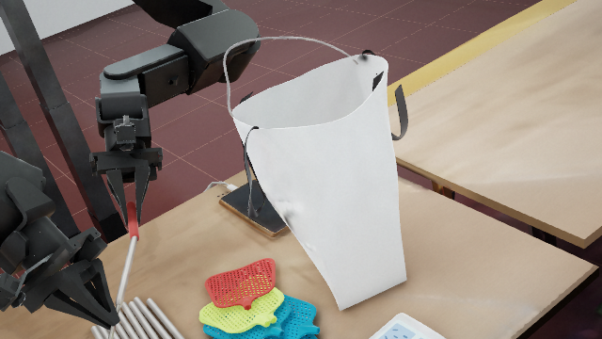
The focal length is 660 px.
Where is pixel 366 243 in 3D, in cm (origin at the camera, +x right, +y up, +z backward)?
(8.4, -9.4, -84.1)

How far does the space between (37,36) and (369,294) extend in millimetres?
872

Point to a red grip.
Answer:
(130,207)

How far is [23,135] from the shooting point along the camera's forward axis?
4.431 ft

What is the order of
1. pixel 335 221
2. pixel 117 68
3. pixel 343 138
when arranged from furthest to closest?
pixel 117 68 → pixel 335 221 → pixel 343 138

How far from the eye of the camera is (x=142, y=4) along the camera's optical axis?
1204 mm

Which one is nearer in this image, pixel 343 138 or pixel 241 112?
pixel 343 138

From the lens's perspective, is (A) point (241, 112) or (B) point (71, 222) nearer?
(A) point (241, 112)

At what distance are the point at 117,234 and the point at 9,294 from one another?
89.8cm

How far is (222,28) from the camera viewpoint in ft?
3.79

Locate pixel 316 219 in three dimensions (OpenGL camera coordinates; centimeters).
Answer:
(1.9, -6.2, -81.3)

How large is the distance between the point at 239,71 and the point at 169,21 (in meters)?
0.16

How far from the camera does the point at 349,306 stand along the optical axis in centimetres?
86.1

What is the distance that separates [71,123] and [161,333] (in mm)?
678

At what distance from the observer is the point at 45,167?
4.587 feet

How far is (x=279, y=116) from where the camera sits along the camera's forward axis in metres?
0.91

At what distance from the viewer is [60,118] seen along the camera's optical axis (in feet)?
4.55

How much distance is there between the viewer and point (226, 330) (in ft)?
2.79

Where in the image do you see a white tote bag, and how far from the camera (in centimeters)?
(316,177), 78.8 centimeters

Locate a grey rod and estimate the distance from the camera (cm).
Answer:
(124,280), 81.8 cm
